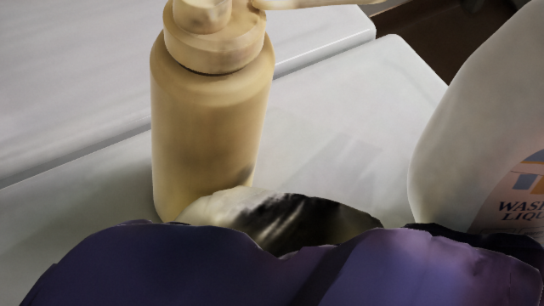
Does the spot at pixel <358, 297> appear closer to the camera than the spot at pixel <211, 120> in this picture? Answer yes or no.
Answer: Yes
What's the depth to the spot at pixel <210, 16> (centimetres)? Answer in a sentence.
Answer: The spot at pixel <210, 16> has a depth from the camera of 43 centimetres.
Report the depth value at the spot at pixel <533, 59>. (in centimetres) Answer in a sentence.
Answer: The camera sees the spot at pixel <533, 59> at a depth of 42 centimetres.
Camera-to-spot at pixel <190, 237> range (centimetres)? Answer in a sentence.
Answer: Seen from the camera, the spot at pixel <190, 237> lies at a depth of 44 centimetres.
